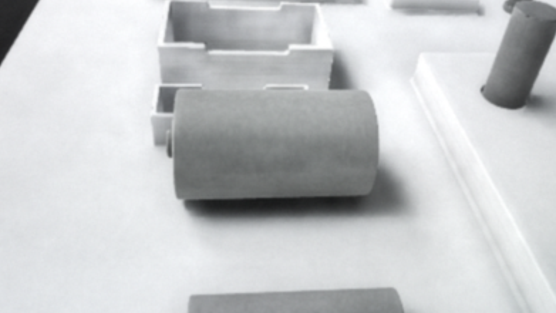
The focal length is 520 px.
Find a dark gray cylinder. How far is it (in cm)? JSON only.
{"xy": [511, 86], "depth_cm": 18.7}
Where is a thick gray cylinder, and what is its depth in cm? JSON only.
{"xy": [265, 128], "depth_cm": 14.4}
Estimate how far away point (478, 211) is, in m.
0.167
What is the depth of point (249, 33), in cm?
23.3
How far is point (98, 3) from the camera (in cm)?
25.2
